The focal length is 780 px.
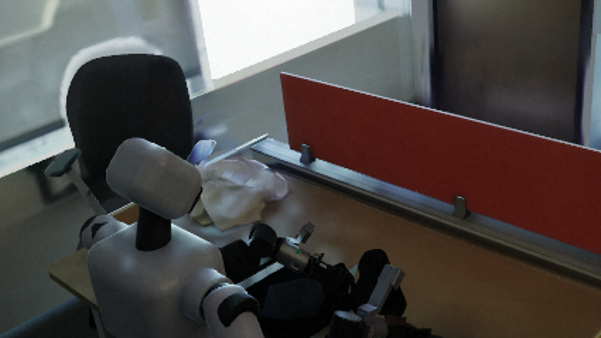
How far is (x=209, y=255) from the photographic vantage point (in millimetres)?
1543

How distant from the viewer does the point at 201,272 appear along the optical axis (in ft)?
4.93

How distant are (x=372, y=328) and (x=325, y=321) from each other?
54.8 cm

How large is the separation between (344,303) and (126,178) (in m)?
0.90

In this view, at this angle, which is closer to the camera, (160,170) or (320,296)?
(160,170)

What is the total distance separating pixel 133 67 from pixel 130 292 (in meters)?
1.91

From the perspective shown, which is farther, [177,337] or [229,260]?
[229,260]

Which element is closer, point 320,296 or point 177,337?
point 177,337

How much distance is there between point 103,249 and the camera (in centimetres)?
158.5

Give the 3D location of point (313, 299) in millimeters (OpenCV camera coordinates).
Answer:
(36, 366, 2205)

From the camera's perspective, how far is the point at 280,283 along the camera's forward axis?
90.40 inches

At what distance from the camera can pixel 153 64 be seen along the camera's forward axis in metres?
3.25

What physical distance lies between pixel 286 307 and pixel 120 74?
4.927 feet

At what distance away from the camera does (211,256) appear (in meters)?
1.54

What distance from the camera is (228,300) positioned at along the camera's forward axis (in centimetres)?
142.6

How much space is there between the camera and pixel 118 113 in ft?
10.91

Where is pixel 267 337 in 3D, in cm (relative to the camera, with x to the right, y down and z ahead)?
(-8.7, 45.0, 209.3)

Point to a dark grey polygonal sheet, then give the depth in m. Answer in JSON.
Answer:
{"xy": [300, 304], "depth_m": 2.184}
